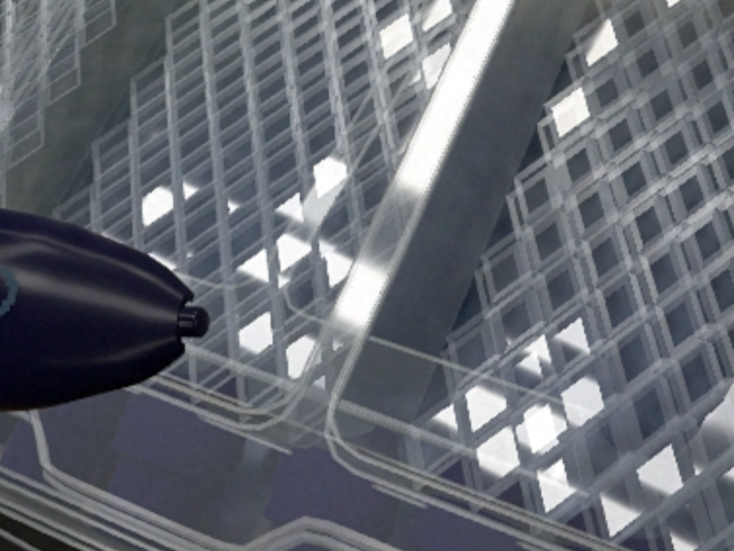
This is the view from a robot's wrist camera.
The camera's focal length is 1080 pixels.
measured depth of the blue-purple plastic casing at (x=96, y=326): 165 millimeters
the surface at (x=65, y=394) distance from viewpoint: 167 millimeters
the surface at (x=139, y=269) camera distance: 169 millimeters
